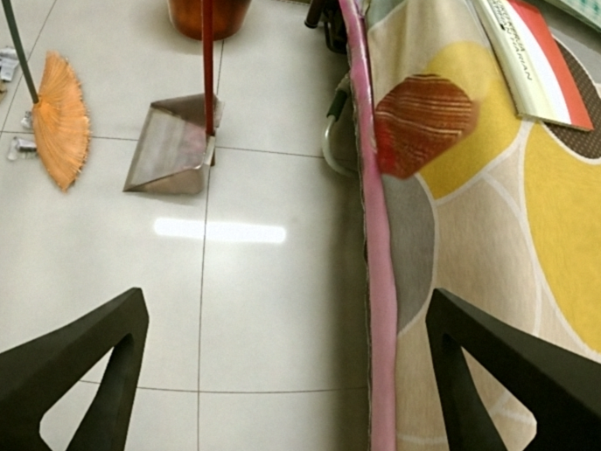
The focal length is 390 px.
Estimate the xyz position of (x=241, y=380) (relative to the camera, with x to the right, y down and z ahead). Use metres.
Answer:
(-0.130, 0.353, 0.836)

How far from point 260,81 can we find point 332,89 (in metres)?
0.22

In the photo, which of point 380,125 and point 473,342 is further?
point 380,125

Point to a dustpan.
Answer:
(164, 155)

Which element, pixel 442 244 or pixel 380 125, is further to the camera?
pixel 380 125

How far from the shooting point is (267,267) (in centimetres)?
92.6

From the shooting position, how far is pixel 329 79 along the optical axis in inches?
44.68

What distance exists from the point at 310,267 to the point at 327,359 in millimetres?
228

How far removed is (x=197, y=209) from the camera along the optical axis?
0.92 meters

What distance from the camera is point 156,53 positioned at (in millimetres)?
1008

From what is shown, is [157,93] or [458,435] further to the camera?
[157,93]

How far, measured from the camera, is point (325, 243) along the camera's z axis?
3.222ft

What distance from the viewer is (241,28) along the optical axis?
3.644 ft

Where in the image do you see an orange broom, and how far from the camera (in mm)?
[67,147], 852 mm

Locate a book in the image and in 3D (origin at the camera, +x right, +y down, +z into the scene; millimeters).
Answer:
(515, 35), at (342, -289, 501)

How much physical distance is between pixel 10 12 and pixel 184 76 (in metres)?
0.55

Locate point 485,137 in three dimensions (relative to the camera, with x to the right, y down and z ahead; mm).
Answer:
(230, -105, 440)

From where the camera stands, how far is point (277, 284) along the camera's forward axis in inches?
36.26

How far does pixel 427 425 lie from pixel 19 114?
3.794 feet

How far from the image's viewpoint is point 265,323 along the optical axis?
0.89 m
